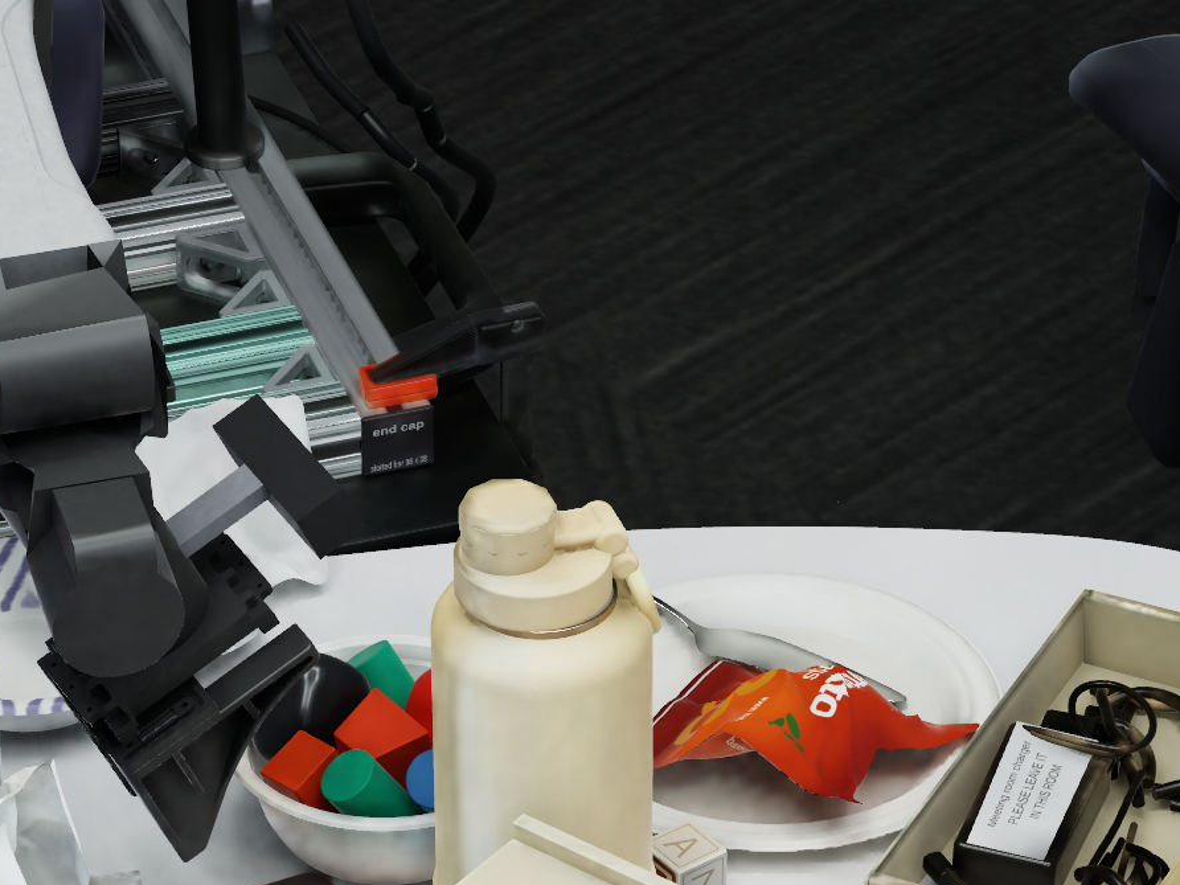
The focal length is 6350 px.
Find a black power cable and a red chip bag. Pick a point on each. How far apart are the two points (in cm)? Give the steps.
Black power cable: at (1114, 744), depth ≈ 300.7 cm
Red chip bag: at (818, 709), depth ≈ 297.4 cm
Gap in the image plane ≈ 14.4 cm
Depth gap = 300.7 - 297.4 = 3.3 cm
Distance = sqrt(gap in the image plane^2 + depth gap^2) = sqrt(14.4^2 + 3.3^2) = 14.8 cm
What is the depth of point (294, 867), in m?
2.97
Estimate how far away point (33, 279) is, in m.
2.71
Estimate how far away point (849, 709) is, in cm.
297.2
